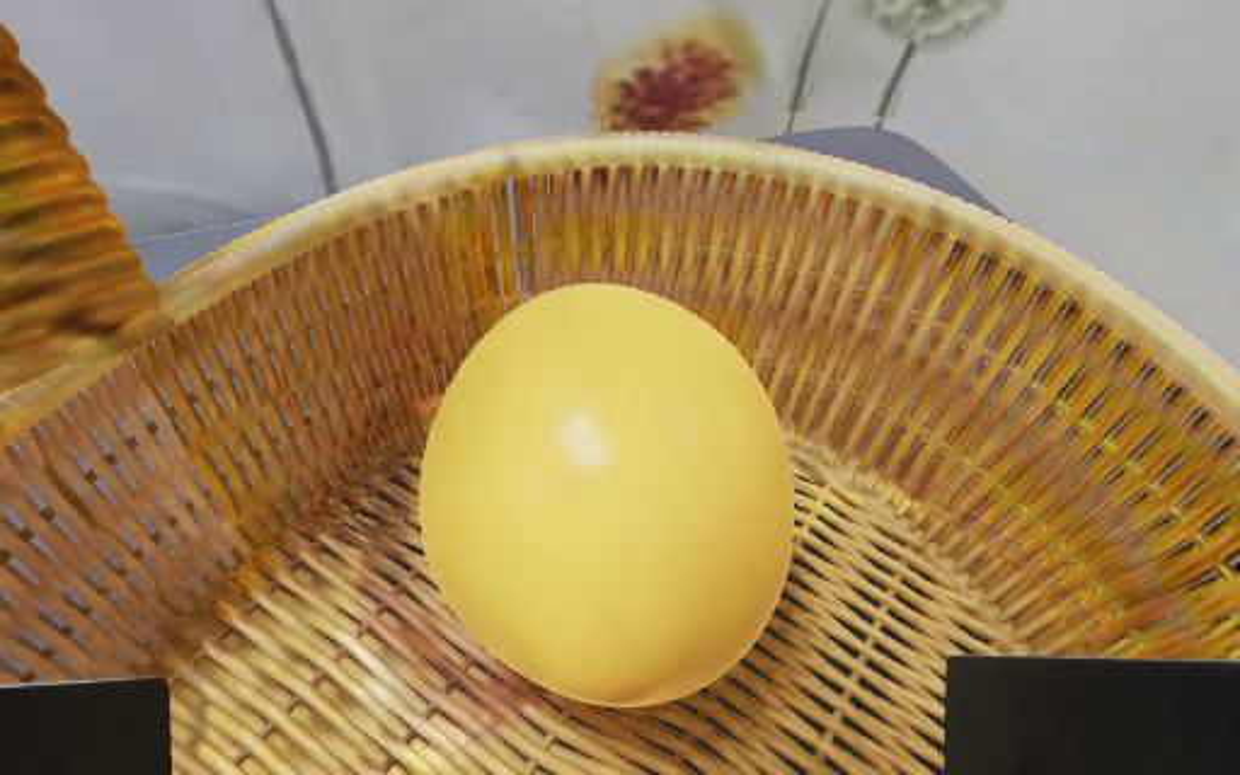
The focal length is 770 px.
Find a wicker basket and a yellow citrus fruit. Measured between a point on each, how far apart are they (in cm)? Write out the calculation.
Wicker basket: at (90, 313), depth ≈ 12.9 cm
Yellow citrus fruit: at (534, 473), depth ≈ 12.4 cm
Difference in the image plane ≈ 7.9 cm
Depth difference = 12.9 − 12.4 = 0.5 cm
Total distance = √(difference in the image plane² + depth difference²) = √(7.9² + 0.5²) = 7.9 cm
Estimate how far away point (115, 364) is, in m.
0.136
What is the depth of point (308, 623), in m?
0.180
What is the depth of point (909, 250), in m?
0.182
